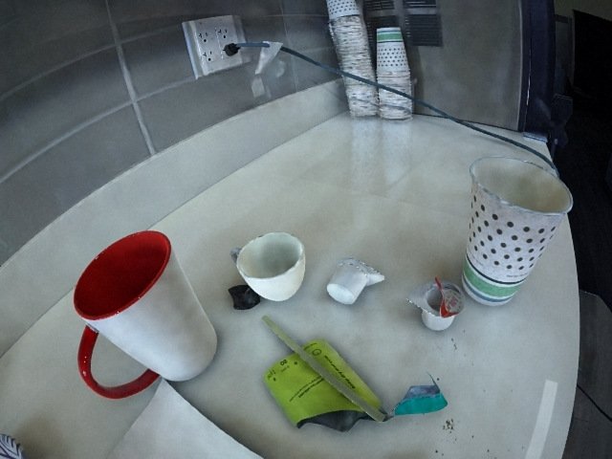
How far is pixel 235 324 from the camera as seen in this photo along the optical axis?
0.244 metres

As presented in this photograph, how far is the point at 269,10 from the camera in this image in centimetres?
48.0

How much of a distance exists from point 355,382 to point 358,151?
439 millimetres

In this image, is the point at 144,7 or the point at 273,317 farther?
the point at 144,7

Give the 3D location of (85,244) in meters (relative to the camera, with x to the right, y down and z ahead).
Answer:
(-0.340, 0.023, 0.330)

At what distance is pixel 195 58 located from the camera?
399 mm

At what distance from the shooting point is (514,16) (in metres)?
0.359

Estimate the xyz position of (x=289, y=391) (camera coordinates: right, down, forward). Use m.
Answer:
(-0.012, 0.119, 0.177)

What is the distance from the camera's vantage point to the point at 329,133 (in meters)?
0.634

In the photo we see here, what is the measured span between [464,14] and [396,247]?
61.4 centimetres

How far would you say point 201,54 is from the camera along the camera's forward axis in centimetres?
40.2

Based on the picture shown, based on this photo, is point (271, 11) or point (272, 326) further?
point (271, 11)

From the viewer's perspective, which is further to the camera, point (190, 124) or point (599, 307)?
point (599, 307)

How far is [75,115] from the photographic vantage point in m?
0.277

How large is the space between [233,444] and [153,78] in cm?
49.3

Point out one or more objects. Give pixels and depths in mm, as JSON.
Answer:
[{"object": "green wrapper", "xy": [317, 396], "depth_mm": 167}, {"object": "white mug", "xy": [142, 317], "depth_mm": 143}, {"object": "tiny white cup", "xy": [433, 301], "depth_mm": 220}, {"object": "paper cup", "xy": [510, 192], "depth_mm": 203}, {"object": "small white creamer cup", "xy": [343, 286], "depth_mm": 227}]

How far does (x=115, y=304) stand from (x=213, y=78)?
0.435 m

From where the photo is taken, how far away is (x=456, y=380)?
16.5 cm
